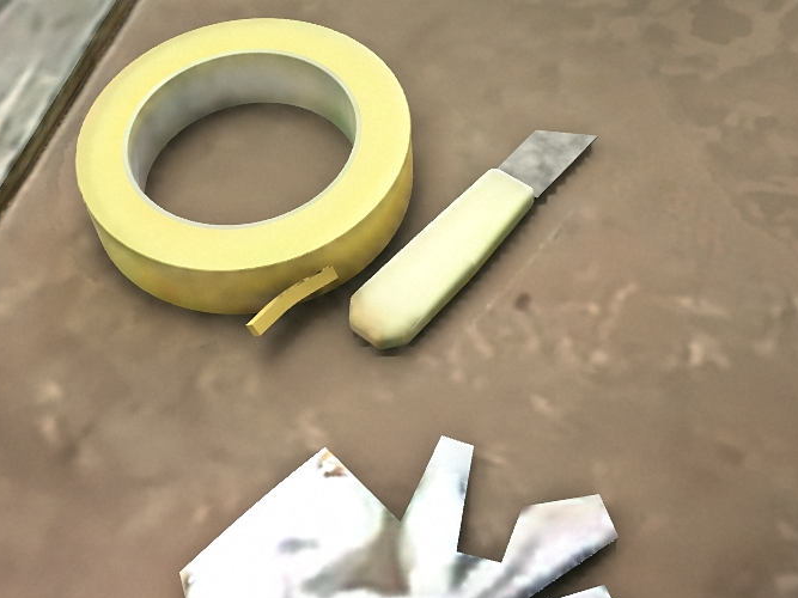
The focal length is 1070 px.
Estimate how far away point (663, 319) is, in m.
0.32
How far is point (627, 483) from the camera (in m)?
0.30
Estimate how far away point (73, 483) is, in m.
0.32
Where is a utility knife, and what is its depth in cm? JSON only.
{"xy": [444, 267], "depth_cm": 33.1}
